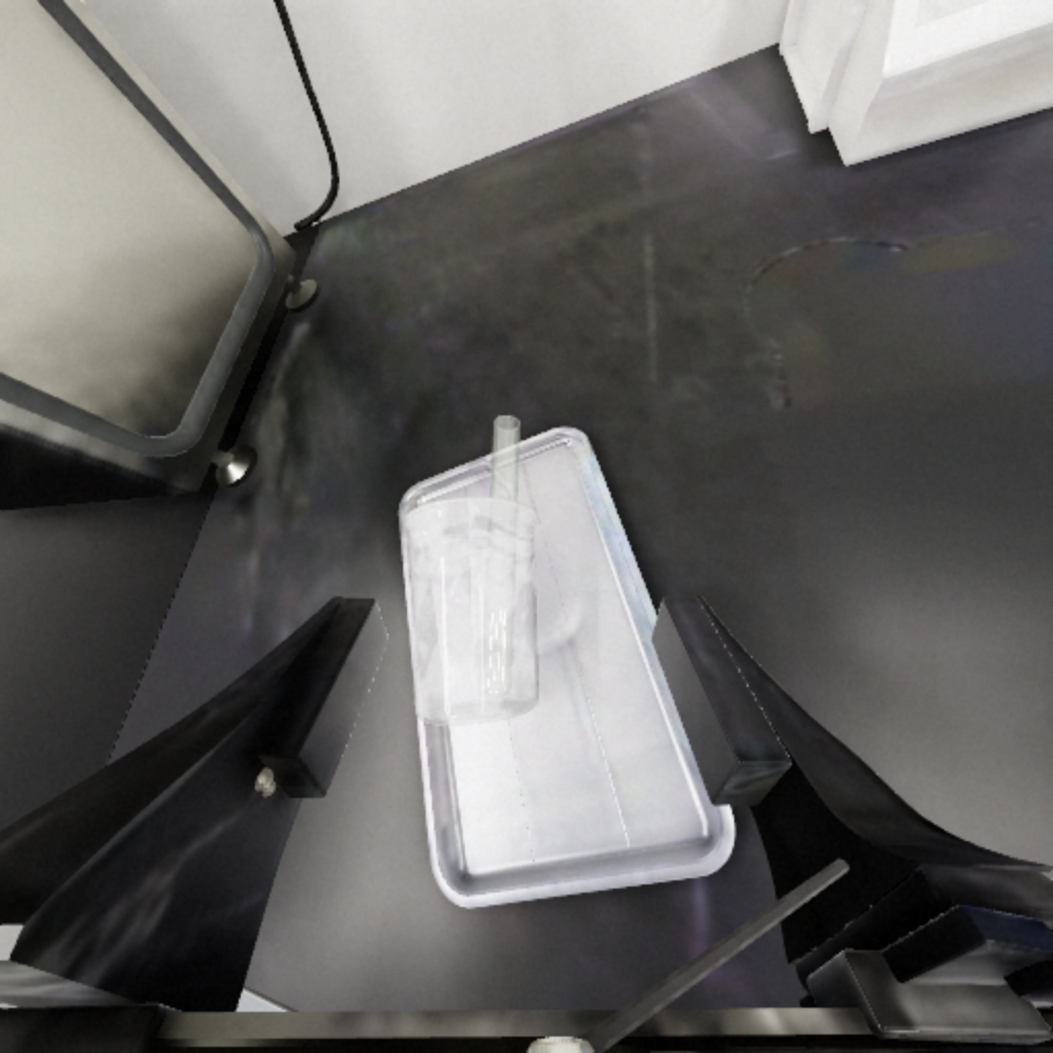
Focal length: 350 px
Measure the width of the clear glass beaker at (451,671) from the image. Give it in centimetres. Digits only.
Answer:
6.3
Determine the length of the clear glass beaker at (451,671). Give it in centimetres. Digits only.
Answer:
10.2
Okay, the clear test tube at (504,428) versus the clear glass beaker at (451,671): which one's closer to the camera?
Answer:
clear glass beaker
Distance, the clear test tube at (504,428) to the clear glass beaker at (451,671) in centimetres? Digits only.
Answer:
15.6
